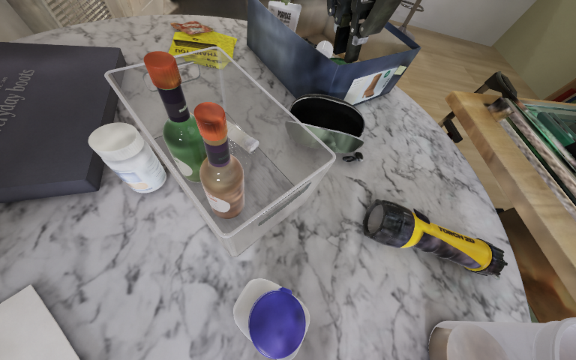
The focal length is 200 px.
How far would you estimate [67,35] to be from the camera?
43.1 centimetres

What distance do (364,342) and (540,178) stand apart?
1.529 ft

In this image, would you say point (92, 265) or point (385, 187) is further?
point (385, 187)

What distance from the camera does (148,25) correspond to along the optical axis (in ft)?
1.645

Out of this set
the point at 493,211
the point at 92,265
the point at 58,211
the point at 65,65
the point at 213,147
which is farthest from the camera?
the point at 493,211

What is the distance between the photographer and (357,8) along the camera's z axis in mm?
246

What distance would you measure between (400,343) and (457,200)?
29.3 centimetres

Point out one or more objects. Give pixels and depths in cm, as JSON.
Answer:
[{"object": "small reddish-brown packet", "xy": [187, 28], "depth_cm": 51.0}, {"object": "yellow black flashlight", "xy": [436, 240], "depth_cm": 28.9}]

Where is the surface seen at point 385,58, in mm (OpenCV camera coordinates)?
(190, -239, 390)

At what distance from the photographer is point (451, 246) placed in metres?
0.289

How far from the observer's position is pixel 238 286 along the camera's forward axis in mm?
258

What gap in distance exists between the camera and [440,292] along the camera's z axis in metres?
0.302

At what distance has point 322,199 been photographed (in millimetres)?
345

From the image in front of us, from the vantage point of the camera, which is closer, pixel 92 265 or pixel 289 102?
pixel 92 265

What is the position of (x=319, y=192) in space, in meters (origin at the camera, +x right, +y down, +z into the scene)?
(0.055, 0.022, 0.350)

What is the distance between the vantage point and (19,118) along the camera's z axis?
283 mm

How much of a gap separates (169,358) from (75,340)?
0.098 m

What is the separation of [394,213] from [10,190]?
486 mm
